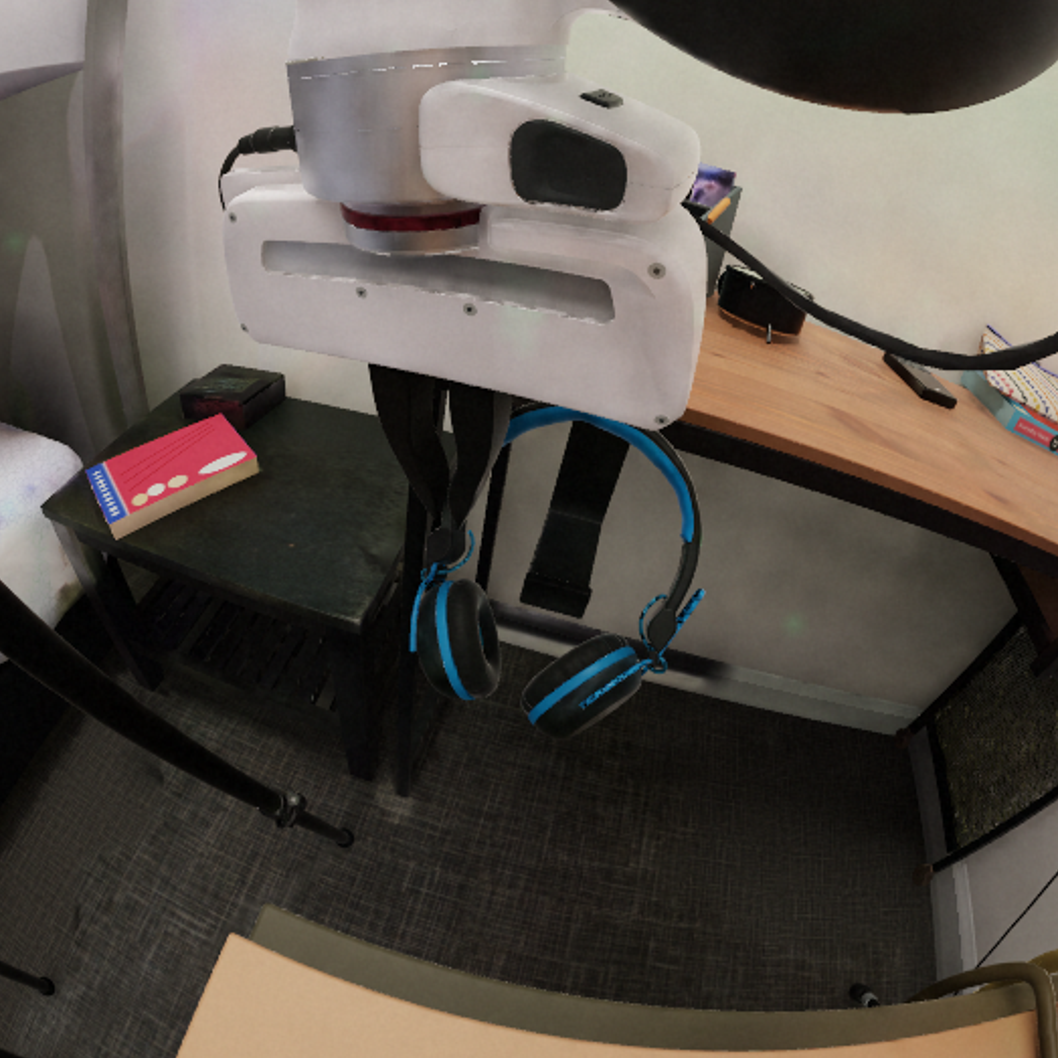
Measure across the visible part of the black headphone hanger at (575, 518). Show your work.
Real size ~ 3.8 cm
Opposite edges: (548, 511), (600, 526)
Size in the image = sqrt((600 - 548)**2 + (526 - 511)**2) = 54 px
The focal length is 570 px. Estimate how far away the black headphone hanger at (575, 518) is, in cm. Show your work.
Distance from the camera = focal length * real size / size in the image = 570 * 3.8 / 54 = 40.1 cm
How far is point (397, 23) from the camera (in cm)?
9.8
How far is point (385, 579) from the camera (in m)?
0.59
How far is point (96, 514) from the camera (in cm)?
57.1
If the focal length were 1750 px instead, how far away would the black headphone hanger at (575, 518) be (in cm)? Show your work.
Distance from the camera = focal length * real size / size in the image = 1750 * 3.8 / 54 = 123.1 cm
